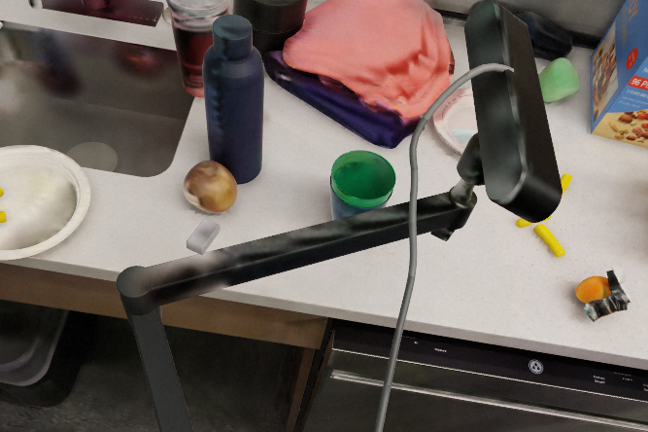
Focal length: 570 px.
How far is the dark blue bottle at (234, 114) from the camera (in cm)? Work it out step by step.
Physical size ≈ 7.0 cm
Opposite edges: (206, 114), (263, 114)
Size in pixels = 263 - 206 = 57 px
Distance = focal length · physical size / size in pixels = 570 · 7.0 / 57 = 70.0 cm
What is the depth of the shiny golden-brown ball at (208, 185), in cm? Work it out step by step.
Physical size ≈ 7.0 cm
Opposite edges: (191, 168), (231, 208)
Size in pixels = √((231 - 191)² + (208 - 168)²) = 57 px
Distance = focal length · physical size / size in pixels = 570 · 7.0 / 57 = 70.0 cm
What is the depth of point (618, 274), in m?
0.692
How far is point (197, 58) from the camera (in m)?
0.795
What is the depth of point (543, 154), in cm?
34.5
